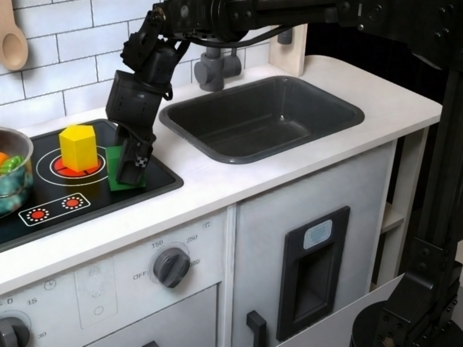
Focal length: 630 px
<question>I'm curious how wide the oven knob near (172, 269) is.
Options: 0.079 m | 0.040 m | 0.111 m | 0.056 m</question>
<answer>0.040 m</answer>
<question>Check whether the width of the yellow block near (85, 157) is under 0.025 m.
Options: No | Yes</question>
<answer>No</answer>
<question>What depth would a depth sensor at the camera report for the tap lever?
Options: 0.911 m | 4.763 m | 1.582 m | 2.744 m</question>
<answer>0.911 m</answer>
